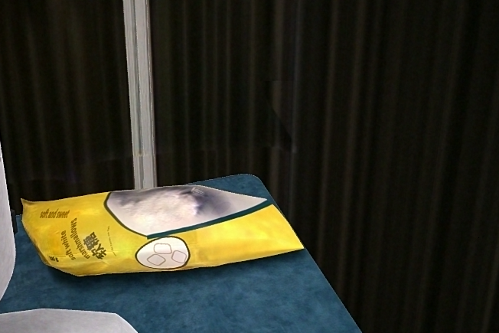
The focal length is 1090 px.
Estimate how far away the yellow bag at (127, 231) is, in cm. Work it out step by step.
True span ≈ 30.6 cm
Edge pixels: (30, 240), (284, 218)
Span in pixels = √((284 − 30)² + (240 − 218)²) = 255 px
Distance = focal length × true span / span in pixels = 1090 × 30.6 / 255 = 130.8 cm
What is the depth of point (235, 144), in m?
1.607
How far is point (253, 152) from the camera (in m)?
1.617
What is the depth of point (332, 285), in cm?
177.1
